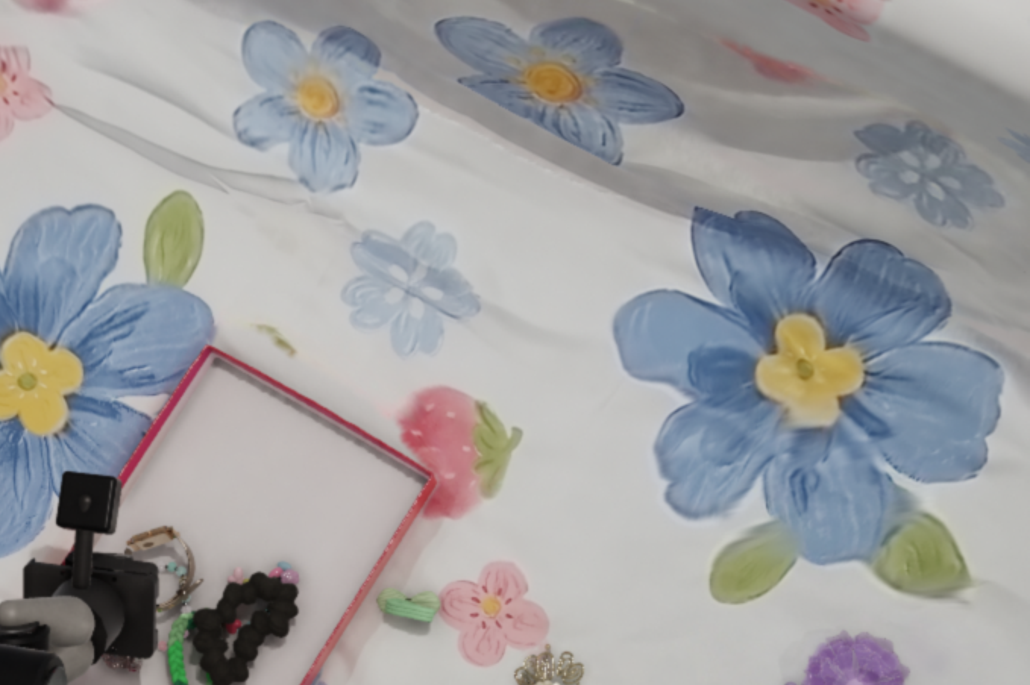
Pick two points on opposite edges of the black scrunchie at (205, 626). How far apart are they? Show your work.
Physical size ~ 9.0 cm
Edges: (201, 668), (279, 580)
Size in pixels = sqrt((279 - 201)**2 + (668 - 580)**2) = 118 px
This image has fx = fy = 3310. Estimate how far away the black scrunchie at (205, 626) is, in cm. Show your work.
Distance from the camera = focal length * physical size / size in pixels = 3310 * 9.0 / 118 = 252.5 cm
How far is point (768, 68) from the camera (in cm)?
227.2
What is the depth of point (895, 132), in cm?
229.9
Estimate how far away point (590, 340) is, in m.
2.532
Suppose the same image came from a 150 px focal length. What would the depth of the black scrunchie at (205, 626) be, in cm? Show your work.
Distance from the camera = focal length * physical size / size in pixels = 150 * 9.0 / 118 = 11.4 cm
